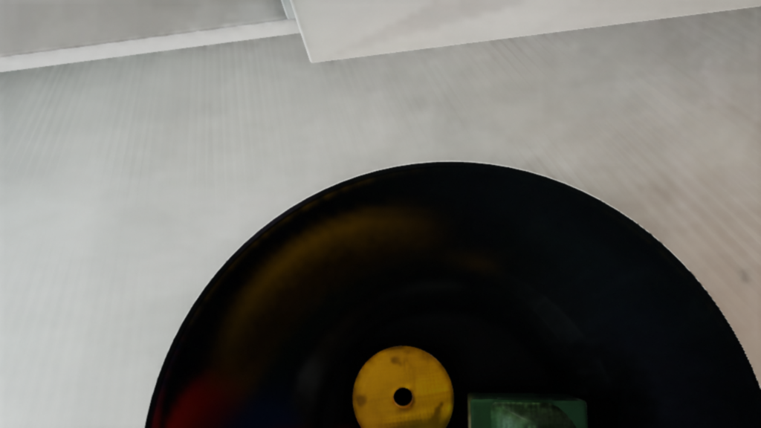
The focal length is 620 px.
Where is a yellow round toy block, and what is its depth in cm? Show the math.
Position in the image: (373, 406)
Opposite edges: (353, 387), (452, 387)
Apparent span = 452 - 353 = 99 px
Actual span: about 3.5 cm
Distance = focal length * actual span / apparent span = 620 * 3.5 / 99 = 21.9 cm
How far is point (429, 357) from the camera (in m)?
0.224
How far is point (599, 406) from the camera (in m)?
0.223
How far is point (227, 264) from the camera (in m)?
0.180
